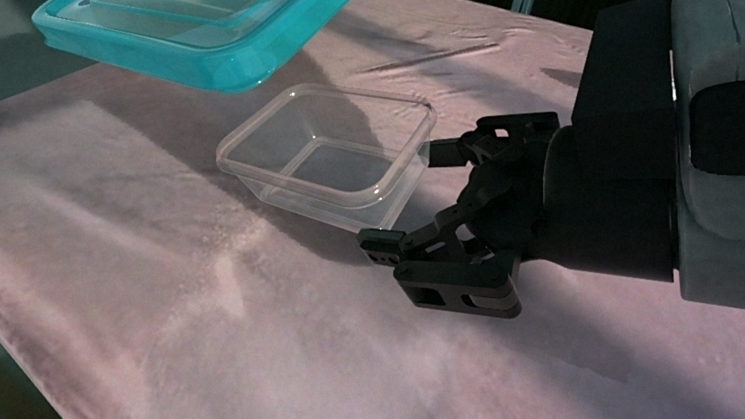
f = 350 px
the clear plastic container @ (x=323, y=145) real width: 140 millimetres.
